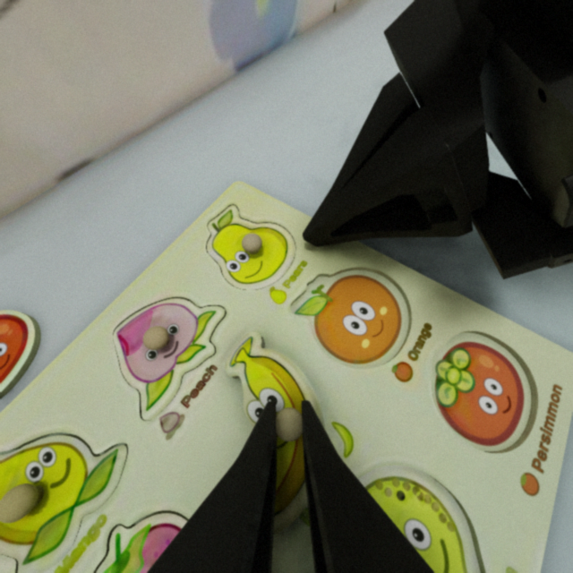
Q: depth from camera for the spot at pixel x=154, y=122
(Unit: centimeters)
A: around 21.6 centimeters
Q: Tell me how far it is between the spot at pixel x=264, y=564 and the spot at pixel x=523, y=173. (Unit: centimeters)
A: around 16.7 centimeters
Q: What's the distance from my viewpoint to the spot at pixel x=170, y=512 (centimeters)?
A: around 10.1 centimeters
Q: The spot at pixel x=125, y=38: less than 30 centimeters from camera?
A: yes
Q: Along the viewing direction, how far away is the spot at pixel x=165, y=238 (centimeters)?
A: around 16.6 centimeters
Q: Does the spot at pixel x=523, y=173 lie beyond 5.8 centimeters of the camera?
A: yes
